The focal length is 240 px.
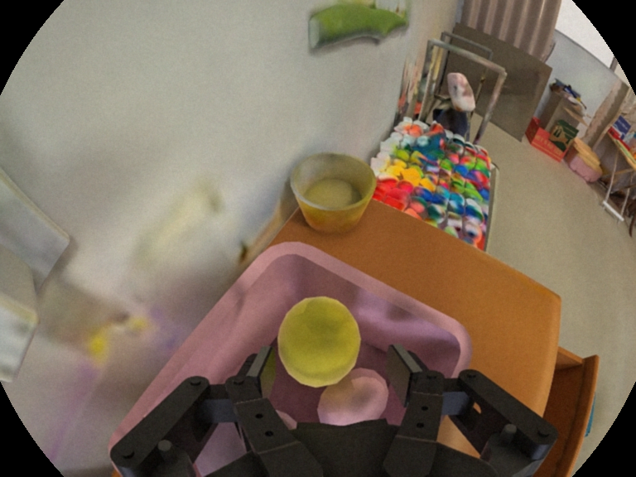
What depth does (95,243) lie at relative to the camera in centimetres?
9.9

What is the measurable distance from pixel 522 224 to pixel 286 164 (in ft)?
3.92

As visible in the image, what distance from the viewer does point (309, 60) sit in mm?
193

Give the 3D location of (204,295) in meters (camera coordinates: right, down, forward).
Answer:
(-0.116, 0.058, 0.222)

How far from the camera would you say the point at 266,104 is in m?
0.18

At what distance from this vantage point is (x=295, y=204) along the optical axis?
319 millimetres

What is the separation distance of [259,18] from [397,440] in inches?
9.25

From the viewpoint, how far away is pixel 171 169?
0.435ft

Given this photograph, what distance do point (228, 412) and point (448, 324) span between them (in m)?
0.14

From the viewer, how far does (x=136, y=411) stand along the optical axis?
9.3 cm

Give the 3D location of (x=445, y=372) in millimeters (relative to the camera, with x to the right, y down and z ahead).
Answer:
(84, 88, 126)

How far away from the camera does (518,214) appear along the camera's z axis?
0.90m

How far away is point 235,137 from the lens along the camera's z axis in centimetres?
17.0

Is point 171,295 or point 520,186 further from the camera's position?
point 520,186

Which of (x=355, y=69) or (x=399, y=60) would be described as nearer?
(x=355, y=69)

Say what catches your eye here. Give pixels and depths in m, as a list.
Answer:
- translucent yellow cup (328, 181): 0.299 m
- yellow-green ovoid (318, 338): 0.101 m

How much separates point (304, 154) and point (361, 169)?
2.81 inches

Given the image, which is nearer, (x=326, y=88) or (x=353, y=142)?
(x=326, y=88)
